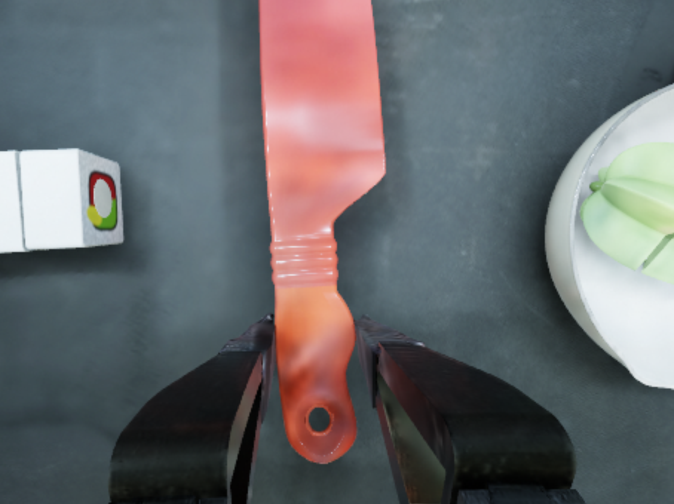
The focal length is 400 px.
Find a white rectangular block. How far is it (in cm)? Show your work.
Location: (86, 208)
Edges: (22, 200), (121, 195)
Size in the image = sqrt((121 - 22)**2 + (200 - 195)**2) = 99 px
Actual size ~ 4.0 cm
Distance from the camera = focal length * actual size / size in the image = 400 * 4.0 / 99 = 16.2 cm
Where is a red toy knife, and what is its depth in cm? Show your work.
Location: (337, 52)
Edges: (267, 174), (385, 168)
Size in the image = sqrt((385 - 267)**2 + (174 - 168)**2) = 118 px
Actual size ~ 4.1 cm
Distance from the camera = focal length * actual size / size in the image = 400 * 4.1 / 118 = 13.9 cm
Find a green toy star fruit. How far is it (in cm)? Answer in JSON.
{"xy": [650, 211], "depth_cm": 14.7}
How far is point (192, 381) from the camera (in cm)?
9.5
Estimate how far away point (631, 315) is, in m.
0.184
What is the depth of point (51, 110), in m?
0.185
